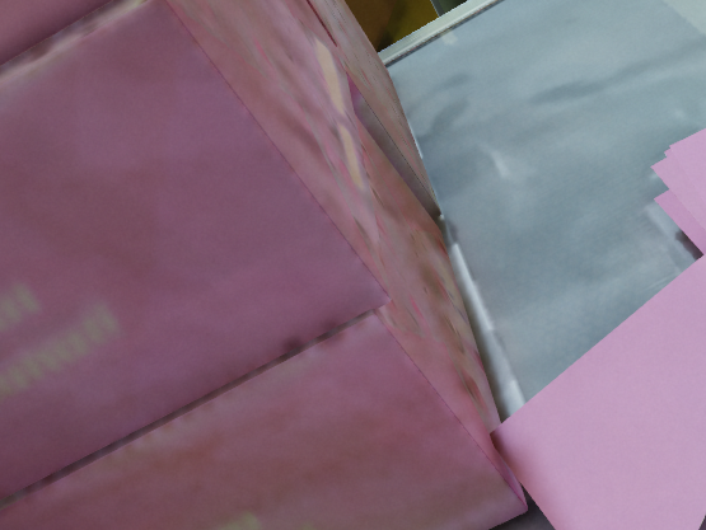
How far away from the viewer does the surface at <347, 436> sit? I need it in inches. 7.9
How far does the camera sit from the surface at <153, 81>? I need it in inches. 5.9
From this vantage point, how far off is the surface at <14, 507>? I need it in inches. 7.9
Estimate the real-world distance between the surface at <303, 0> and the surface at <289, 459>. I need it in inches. 5.0
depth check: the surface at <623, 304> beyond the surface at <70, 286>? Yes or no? Yes.
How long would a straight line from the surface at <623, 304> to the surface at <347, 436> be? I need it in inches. 3.6
